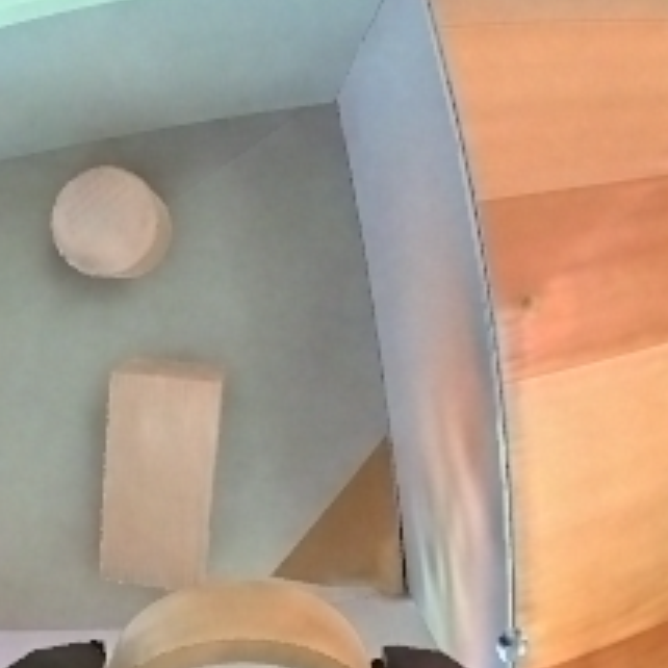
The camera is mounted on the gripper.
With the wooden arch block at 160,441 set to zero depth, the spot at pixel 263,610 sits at -7.8 cm.
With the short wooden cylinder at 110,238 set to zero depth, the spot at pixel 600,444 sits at -4.5 cm.
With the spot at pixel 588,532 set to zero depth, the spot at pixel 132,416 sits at 4.7 cm.
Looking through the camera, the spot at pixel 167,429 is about 15.6 cm away.
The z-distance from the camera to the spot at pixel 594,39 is 10.1 cm.
